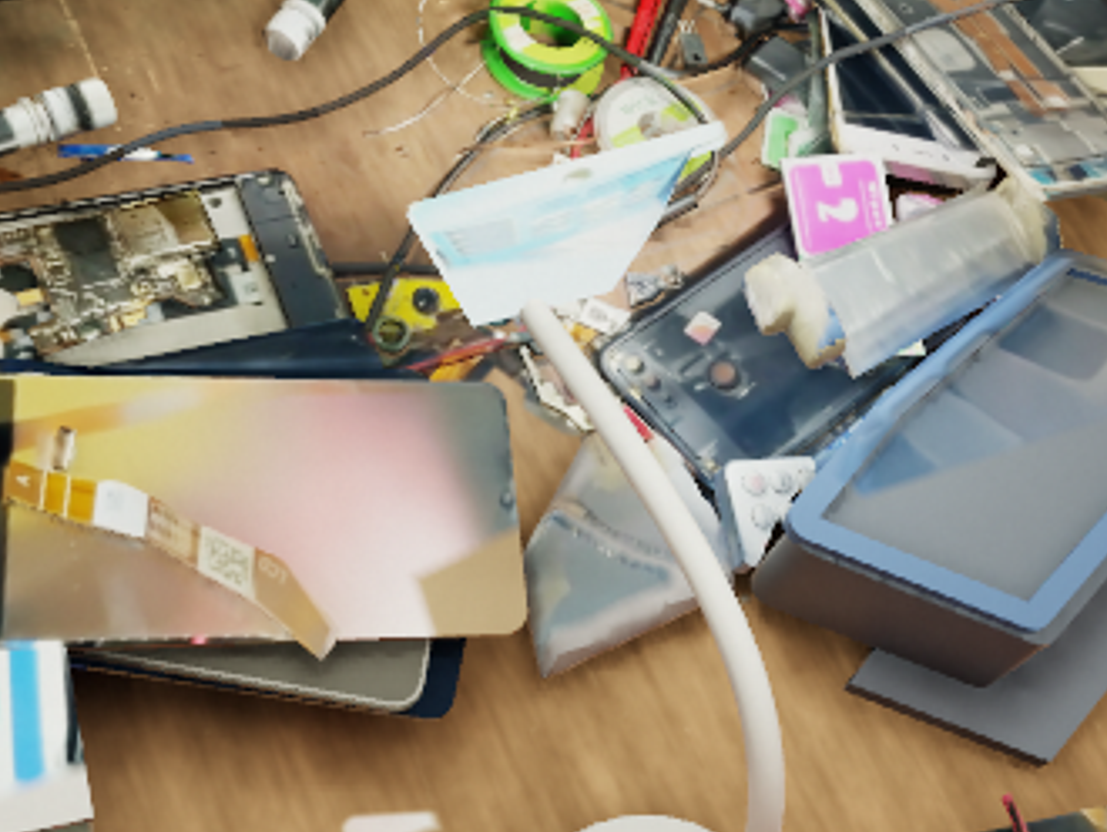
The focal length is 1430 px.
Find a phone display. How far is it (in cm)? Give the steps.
Location: (129, 521)
Endpoints: (207, 646), (211, 379)
Apparent size = √((211 - 207)² + (646 - 379)²) = 267 px
Real size ≈ 7.9 cm
Depth = focal length × real size / apparent size = 1430 × 7.9 / 267 = 42.3 cm
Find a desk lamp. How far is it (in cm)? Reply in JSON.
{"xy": [582, 213], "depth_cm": 38.0}
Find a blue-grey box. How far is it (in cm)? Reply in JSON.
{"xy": [1071, 417], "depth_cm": 50.1}
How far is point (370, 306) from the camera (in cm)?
49.1
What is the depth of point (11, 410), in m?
0.392
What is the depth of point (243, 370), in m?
0.444
